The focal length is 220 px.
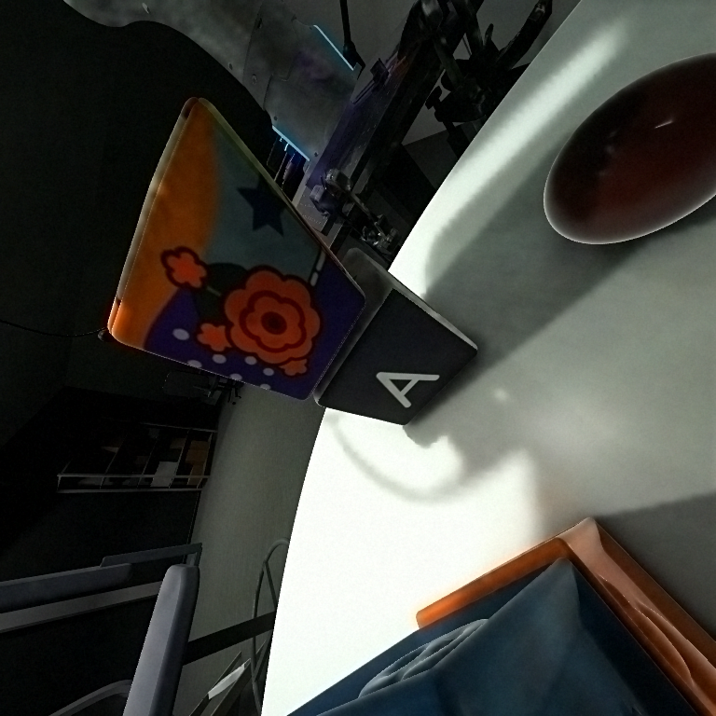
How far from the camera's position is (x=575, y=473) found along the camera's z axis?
89 mm

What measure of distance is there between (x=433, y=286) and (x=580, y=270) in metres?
0.09

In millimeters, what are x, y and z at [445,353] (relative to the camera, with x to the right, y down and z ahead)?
(49, -2, 122)

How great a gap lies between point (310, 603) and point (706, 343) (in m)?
0.28

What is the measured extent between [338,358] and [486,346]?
92 millimetres

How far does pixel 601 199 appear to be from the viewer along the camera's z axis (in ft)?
0.26

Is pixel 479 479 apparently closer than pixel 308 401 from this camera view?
Yes

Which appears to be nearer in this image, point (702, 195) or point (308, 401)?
point (702, 195)

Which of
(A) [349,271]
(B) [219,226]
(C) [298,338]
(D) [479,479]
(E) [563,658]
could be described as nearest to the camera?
(E) [563,658]

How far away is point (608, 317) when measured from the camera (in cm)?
9.6

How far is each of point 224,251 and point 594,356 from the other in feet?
0.50

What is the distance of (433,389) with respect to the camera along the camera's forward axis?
13.8 cm

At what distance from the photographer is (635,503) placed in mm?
76

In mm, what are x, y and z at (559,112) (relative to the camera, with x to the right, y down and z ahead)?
(136, -165, 146)

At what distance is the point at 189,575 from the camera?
26.84 inches

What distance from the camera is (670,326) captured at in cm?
8.3

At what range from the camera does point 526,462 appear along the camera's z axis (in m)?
0.10
